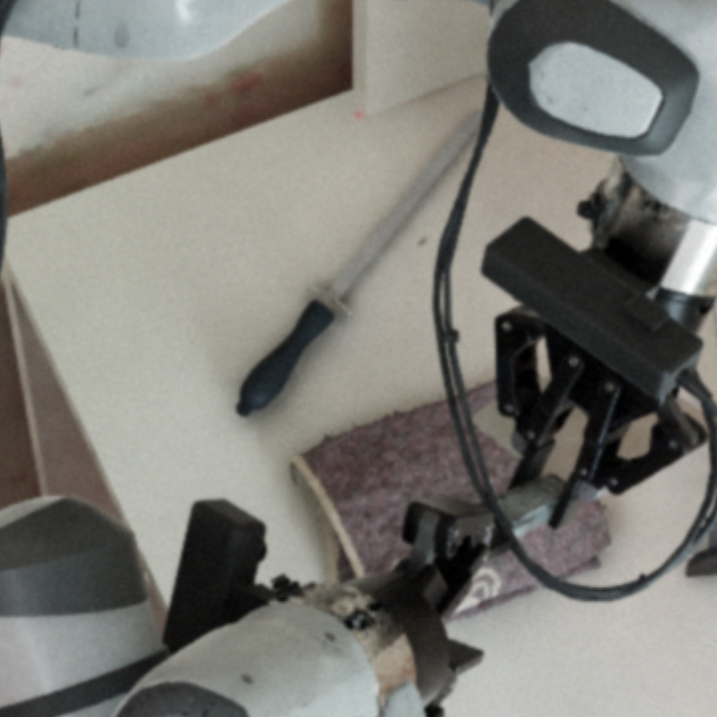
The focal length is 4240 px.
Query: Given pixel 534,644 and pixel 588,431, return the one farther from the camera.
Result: pixel 534,644
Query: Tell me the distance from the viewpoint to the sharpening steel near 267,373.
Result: around 2.92 m
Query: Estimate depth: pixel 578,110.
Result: around 2.19 m
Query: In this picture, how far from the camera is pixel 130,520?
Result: around 2.90 m
